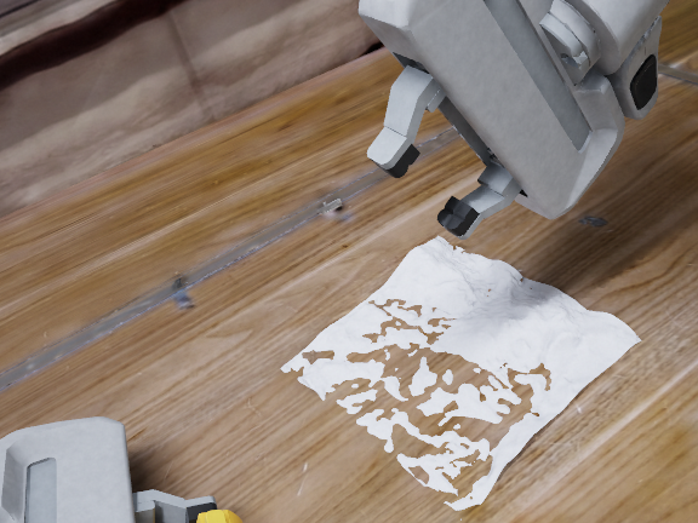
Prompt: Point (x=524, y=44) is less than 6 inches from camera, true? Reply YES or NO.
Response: NO

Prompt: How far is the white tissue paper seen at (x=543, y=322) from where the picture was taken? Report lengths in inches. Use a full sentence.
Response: The distance from the camera to the white tissue paper seen at (x=543, y=322) is 19.8 inches.

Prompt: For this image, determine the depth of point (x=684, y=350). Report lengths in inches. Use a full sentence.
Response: From the look of it, point (x=684, y=350) is 18.5 inches from the camera.

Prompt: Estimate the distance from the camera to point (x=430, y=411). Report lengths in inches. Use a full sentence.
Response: From the look of it, point (x=430, y=411) is 18.6 inches from the camera.

